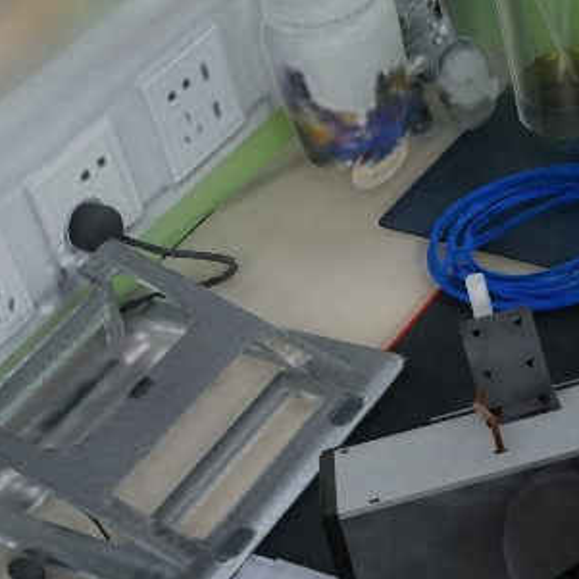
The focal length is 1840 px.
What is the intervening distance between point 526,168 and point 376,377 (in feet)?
0.756

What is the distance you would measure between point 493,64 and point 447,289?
0.206 meters

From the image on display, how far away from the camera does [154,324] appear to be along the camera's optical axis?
1.231 metres

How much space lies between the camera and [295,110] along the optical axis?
4.280ft

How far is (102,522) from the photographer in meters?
1.054

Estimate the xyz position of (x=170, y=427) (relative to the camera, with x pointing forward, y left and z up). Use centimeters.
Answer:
(109.9, 7.1, -8.2)

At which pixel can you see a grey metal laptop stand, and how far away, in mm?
(31, 468), 1075 mm

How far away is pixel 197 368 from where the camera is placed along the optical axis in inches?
44.47

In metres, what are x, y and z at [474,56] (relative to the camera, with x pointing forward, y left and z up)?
(1.284, -0.128, 0.162)

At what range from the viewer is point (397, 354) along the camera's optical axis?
1.143 m

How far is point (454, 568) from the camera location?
0.612 meters

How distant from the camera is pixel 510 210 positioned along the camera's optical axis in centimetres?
124.3

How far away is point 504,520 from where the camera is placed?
608 millimetres

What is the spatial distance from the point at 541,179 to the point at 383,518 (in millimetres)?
675

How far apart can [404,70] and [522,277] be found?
8.43 inches
